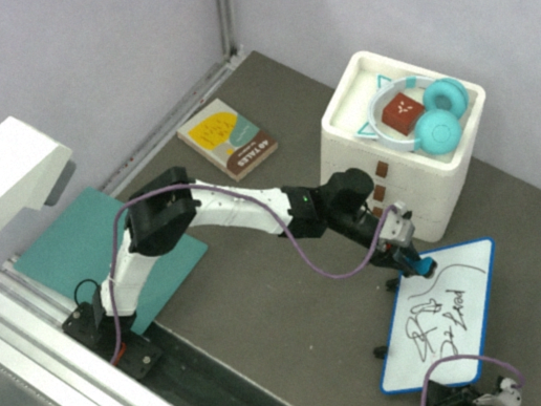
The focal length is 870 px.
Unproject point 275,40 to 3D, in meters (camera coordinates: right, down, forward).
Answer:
(0.011, -0.381, 2.047)

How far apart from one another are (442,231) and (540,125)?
0.29 m

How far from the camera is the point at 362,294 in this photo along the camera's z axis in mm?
1721

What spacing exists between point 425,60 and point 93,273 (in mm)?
805

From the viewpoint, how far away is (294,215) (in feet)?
4.66

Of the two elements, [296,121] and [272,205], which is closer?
[272,205]

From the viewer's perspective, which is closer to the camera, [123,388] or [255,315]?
[123,388]

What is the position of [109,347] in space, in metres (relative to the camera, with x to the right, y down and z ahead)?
(-0.298, 0.268, 1.617)

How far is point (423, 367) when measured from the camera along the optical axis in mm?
1543

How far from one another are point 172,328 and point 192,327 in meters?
0.04

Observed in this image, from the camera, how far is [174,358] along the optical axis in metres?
1.66

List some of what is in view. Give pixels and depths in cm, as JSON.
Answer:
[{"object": "reddish-brown box", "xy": [404, 123], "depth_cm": 161.3}, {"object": "blue bone-shaped whiteboard eraser", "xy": [423, 265], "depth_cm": 153.9}]

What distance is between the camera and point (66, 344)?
0.58m

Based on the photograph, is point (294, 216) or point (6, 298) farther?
point (294, 216)

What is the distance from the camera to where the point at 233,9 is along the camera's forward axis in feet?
6.65

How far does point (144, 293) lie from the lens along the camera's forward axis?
5.705 ft

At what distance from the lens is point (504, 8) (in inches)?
61.54

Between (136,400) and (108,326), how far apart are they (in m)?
1.01
